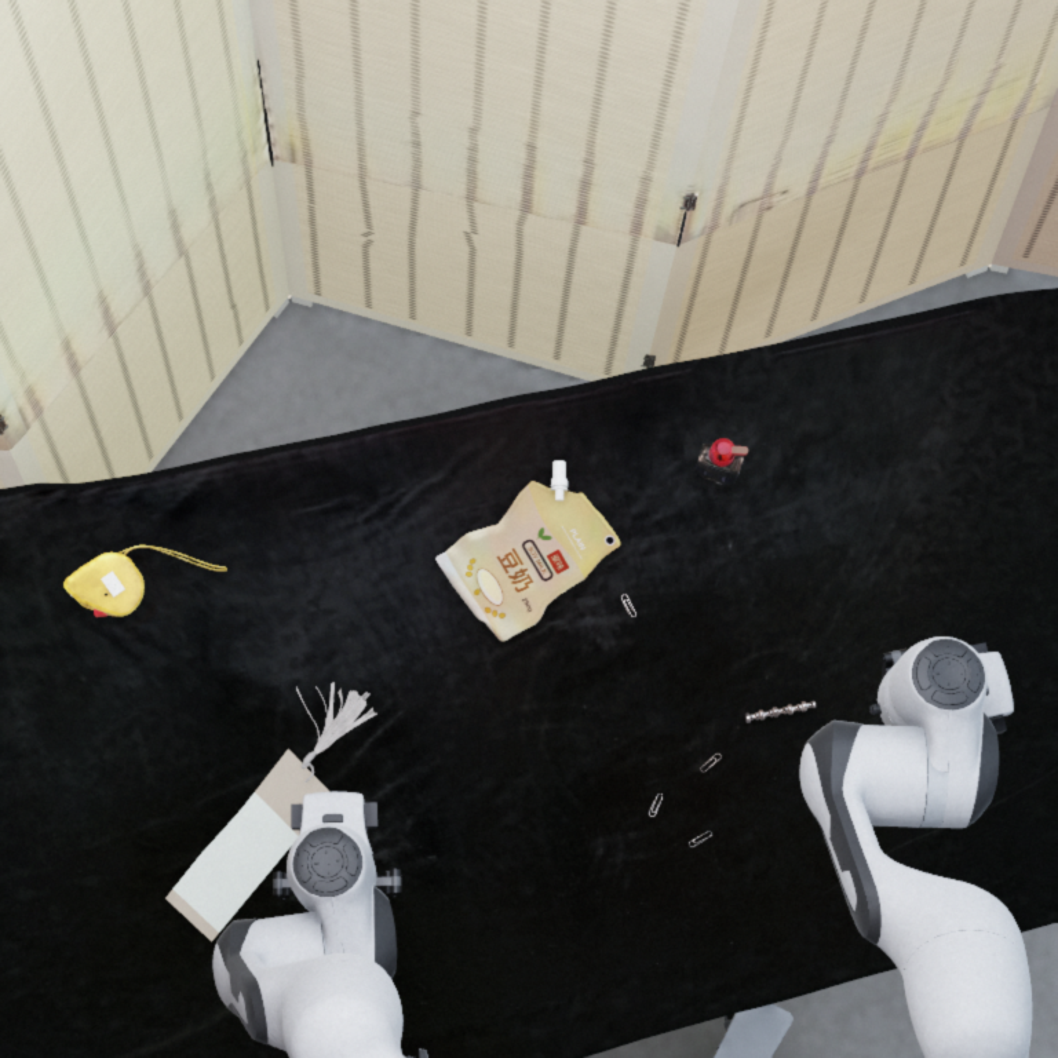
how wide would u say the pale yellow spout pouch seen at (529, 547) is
I'd estimate 0.4 feet.

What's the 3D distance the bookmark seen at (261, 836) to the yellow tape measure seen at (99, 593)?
Somewhere around 1.1 feet.

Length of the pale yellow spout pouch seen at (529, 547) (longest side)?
Somewhere around 0.6 feet.

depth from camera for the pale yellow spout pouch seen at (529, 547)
10.5 feet, roughly.

